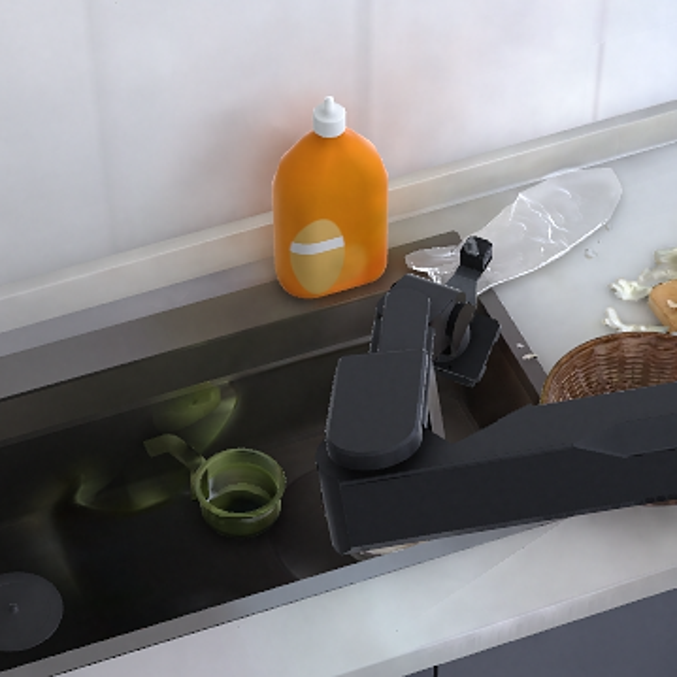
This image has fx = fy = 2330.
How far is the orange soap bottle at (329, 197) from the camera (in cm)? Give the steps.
Real span ≈ 13.1 cm
Edge pixels: (272, 197), (388, 197)
Span in pixels = 388 - 272 = 116 px
Depth = focal length · real span / span in pixels = 2330 · 13.1 / 116 = 263.1 cm
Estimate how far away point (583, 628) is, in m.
2.469
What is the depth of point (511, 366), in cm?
261.8
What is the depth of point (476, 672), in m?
2.456
